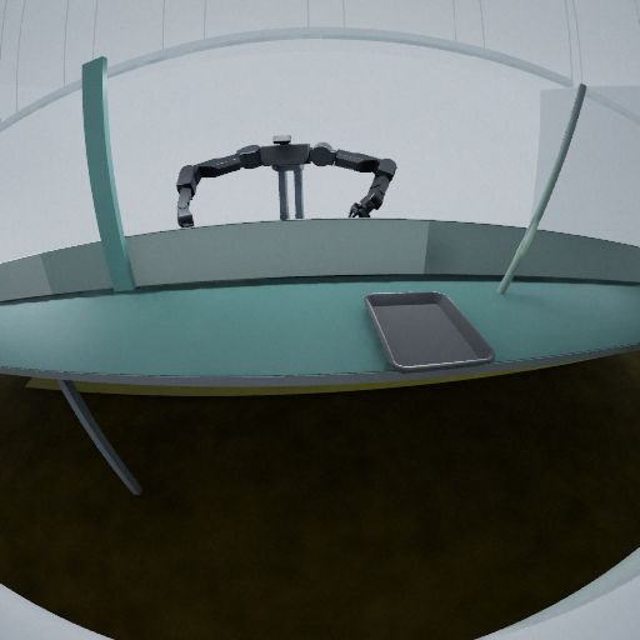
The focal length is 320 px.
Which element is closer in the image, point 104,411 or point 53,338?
point 53,338

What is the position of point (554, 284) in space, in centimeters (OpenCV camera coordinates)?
(107.9, -16.4, 117.7)

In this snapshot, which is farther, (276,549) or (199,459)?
(199,459)

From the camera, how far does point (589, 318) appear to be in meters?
0.907

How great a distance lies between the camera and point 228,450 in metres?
1.437

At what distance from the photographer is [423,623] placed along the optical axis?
700mm

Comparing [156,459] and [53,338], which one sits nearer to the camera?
[53,338]

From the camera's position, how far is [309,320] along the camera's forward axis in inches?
36.76

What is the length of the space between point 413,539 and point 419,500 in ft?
0.629

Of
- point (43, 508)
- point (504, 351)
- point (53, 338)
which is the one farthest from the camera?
point (43, 508)

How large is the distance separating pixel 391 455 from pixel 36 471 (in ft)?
6.456

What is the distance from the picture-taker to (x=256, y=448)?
1458 mm

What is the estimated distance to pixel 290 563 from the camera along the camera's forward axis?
0.952m

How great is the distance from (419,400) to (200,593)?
1469mm

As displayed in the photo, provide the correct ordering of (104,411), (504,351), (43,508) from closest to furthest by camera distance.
(504,351), (43,508), (104,411)

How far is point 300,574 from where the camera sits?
910 millimetres

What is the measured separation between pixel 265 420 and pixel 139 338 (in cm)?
93.7

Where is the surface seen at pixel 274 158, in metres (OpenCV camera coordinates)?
(-0.246, -0.873, 1.545)

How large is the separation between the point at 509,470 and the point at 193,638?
153.7cm

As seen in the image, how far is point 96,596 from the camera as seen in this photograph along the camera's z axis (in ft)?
2.225

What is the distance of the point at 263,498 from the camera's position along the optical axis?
1.212 m

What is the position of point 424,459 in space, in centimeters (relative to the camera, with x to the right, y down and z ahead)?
(50.1, 66.9, 136.4)

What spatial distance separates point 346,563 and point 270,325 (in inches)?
36.80
